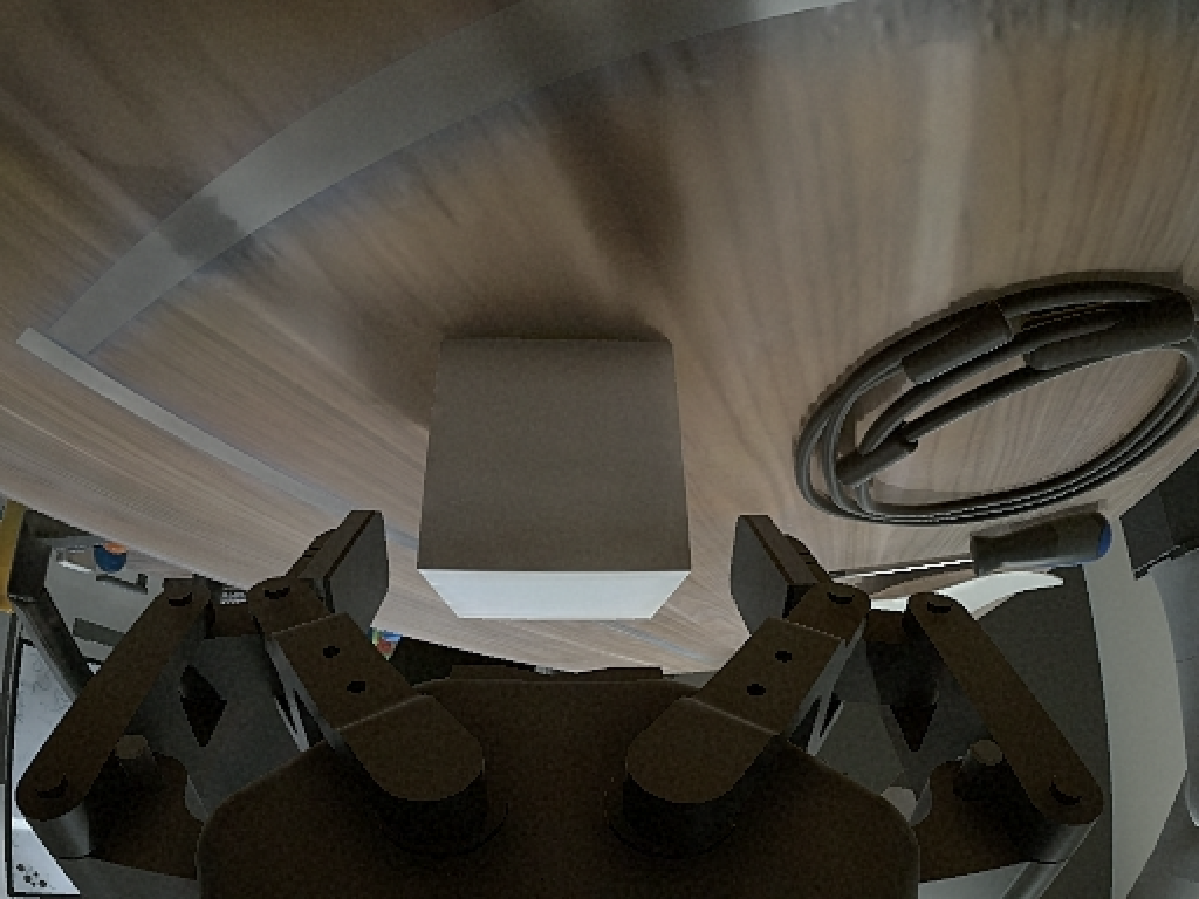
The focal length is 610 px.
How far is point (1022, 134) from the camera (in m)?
0.096
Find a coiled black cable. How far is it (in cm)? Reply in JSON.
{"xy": [980, 345], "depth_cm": 14.7}
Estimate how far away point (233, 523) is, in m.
0.311
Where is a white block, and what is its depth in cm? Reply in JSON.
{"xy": [542, 455], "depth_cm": 15.0}
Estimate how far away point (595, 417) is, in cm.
15.5
